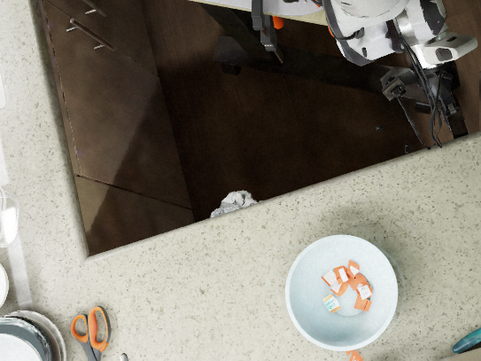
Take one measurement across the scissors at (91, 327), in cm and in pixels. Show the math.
Physical size ≈ 7.7 cm
Opposite edges: (84, 313), (103, 351)
Size in the image = √((103 − 84)² + (351 − 313)²) = 42 px
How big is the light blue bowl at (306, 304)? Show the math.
Physical size ≈ 18.5 cm
Opposite edges: (341, 234), (341, 351)
Size in the image = 351 − 234 = 117 px
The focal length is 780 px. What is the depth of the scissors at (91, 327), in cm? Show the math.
Depth = focal length × physical size / size in the image = 780 × 7.7 / 42 = 143.0 cm
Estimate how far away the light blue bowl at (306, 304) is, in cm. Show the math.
Depth = focal length × physical size / size in the image = 780 × 18.5 / 117 = 123.3 cm
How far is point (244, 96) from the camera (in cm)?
235.8
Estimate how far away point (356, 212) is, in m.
1.364
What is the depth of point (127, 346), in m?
1.388
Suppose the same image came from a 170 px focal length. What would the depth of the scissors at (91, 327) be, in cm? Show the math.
Depth = focal length × physical size / size in the image = 170 × 7.7 / 42 = 31.2 cm
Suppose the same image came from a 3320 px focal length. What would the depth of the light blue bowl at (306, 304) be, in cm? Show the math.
Depth = focal length × physical size / size in the image = 3320 × 18.5 / 117 = 525.0 cm
